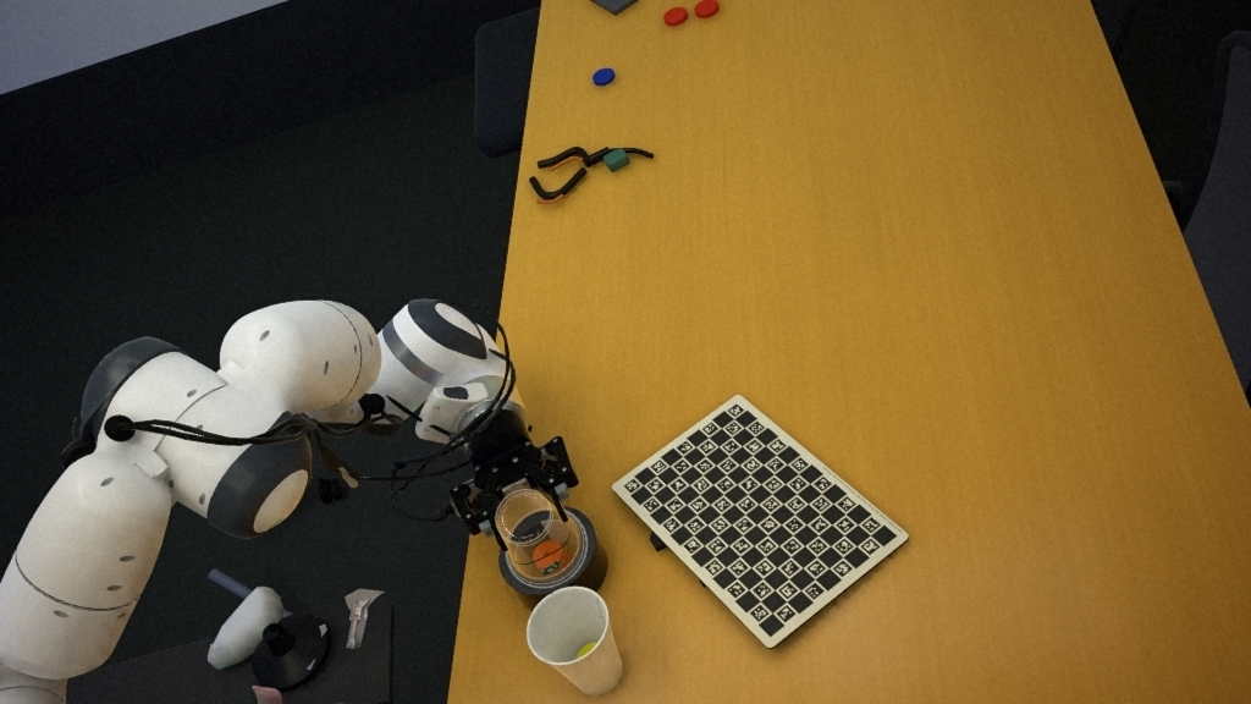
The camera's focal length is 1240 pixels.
Before I pick it up, is the white cup seen at (568, 606) wider than 0.17 m? (Y/N)
N
The white cup seen at (568, 606), length end to end, in m? No need to be exact.
Around 0.1 m
What's the depth to the clear plastic cup seen at (538, 550), in m? No need to be exact.
Around 1.3 m
